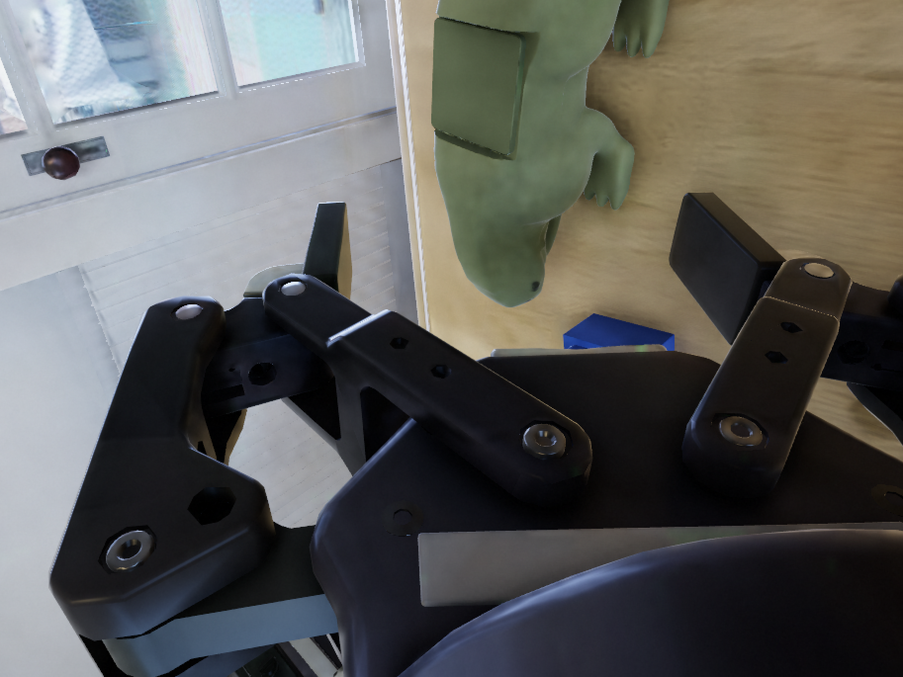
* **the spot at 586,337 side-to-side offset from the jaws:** 0.04 meters right
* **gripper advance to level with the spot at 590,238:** 0.03 meters
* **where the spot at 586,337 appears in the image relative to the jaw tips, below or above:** below
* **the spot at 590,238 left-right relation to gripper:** right
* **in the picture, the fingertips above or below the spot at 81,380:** above
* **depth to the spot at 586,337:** 0.21 meters
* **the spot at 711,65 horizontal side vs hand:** right
